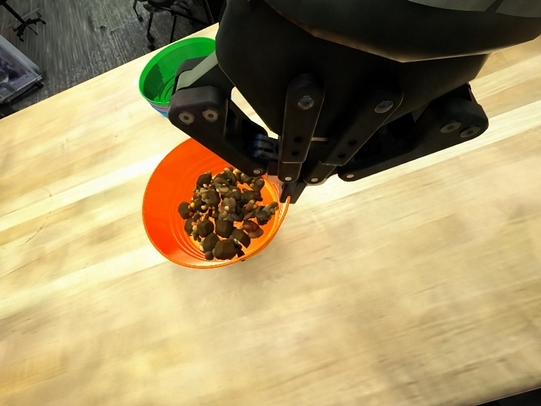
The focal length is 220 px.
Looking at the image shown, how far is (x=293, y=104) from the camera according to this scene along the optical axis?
72 mm

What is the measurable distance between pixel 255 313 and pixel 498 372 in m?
0.182

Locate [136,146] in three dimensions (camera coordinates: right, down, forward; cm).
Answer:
(-20.8, -8.6, 31.4)

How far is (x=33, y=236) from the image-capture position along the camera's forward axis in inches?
10.92

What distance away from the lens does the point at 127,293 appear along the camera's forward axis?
229 millimetres

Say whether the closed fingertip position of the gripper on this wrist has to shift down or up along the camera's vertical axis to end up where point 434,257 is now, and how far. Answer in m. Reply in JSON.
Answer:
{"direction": "down", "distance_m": 0.057}

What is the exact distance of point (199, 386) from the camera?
0.189m

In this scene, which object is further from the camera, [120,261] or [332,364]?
[120,261]

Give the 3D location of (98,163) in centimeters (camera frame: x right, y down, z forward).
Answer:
(-26.8, -6.2, 31.2)

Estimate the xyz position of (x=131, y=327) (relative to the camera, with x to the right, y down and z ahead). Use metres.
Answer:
(-0.147, 0.130, 0.214)

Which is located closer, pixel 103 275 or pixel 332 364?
pixel 332 364

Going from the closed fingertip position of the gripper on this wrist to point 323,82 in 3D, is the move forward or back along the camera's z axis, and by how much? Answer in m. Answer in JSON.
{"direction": "back", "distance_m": 0.100}

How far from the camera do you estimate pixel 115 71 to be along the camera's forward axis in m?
0.402

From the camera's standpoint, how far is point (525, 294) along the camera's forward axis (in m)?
0.188

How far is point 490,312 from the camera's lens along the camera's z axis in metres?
0.186

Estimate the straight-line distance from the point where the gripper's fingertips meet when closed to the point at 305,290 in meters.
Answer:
0.100

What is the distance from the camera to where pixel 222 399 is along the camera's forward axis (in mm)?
183

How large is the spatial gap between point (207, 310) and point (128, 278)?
105 mm

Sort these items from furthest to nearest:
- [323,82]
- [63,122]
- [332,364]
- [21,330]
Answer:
1. [63,122]
2. [21,330]
3. [332,364]
4. [323,82]

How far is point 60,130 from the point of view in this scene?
358 millimetres

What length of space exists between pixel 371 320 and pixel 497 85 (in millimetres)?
294

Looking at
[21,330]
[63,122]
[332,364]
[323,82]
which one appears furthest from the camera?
[63,122]

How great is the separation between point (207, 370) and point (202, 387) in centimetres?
1.3

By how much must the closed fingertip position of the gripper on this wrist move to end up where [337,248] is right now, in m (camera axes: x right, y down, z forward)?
(0.052, 0.053, 0.048)

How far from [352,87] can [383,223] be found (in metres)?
0.180

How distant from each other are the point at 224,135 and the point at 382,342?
0.670 feet

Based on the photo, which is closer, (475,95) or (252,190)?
(252,190)
